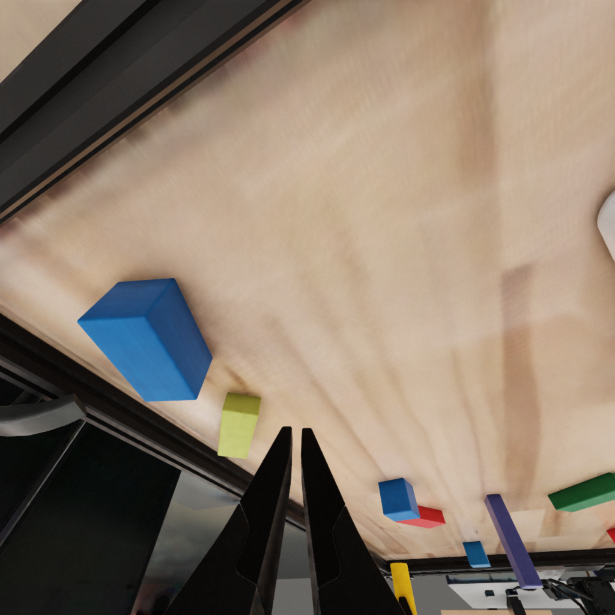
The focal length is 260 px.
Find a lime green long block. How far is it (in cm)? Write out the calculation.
Location: (238, 438)
Edge pixels: (221, 423), (254, 428)
Size in pixels = sqrt((254 - 221)^2 + (428 - 423)^2) = 33 px
Physical size: about 2.4 cm
Distance = focal length * physical size / size in pixels = 260 * 2.4 / 33 = 18.9 cm
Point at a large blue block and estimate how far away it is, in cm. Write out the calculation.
Location: (169, 354)
Edge pixels: (113, 286), (201, 388)
Size in pixels = sqrt((201 - 113)^2 + (388 - 286)^2) = 135 px
Physical size: about 6.7 cm
Distance = focal length * physical size / size in pixels = 260 * 6.7 / 135 = 12.9 cm
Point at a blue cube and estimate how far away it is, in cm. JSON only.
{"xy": [471, 550], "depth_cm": 46.3}
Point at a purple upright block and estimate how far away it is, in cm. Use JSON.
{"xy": [511, 545], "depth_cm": 27.9}
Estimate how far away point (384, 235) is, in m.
0.11
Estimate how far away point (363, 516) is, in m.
0.38
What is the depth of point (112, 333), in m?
0.11
